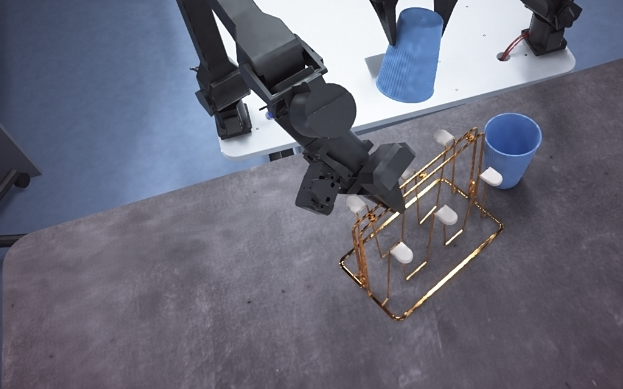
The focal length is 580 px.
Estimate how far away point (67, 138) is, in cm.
217.8
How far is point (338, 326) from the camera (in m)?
0.845
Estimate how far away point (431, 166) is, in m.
0.979
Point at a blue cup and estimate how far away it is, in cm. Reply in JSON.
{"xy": [410, 77], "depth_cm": 78.0}
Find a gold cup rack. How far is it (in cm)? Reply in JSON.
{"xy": [448, 213], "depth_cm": 75.7}
